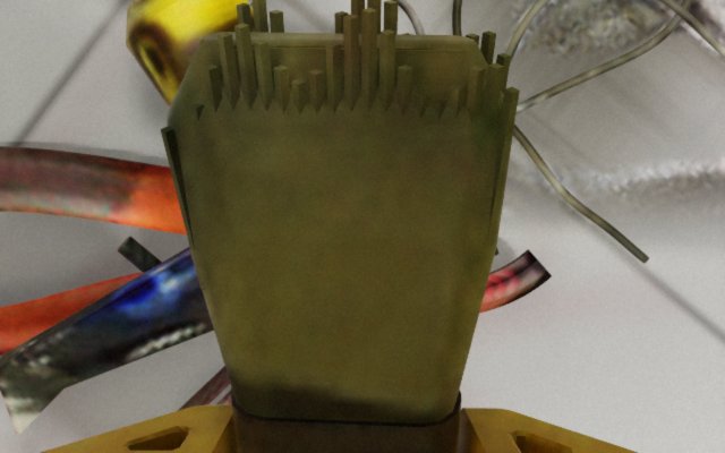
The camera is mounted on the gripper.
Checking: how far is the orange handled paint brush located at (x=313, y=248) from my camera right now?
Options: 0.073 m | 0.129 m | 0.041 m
0.073 m

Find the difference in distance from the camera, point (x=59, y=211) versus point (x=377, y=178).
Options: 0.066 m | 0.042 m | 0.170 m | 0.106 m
0.170 m

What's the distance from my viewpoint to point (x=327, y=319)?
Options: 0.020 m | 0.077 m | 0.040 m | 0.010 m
0.077 m

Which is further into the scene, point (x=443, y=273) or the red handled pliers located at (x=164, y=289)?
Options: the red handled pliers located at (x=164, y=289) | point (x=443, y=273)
the red handled pliers located at (x=164, y=289)

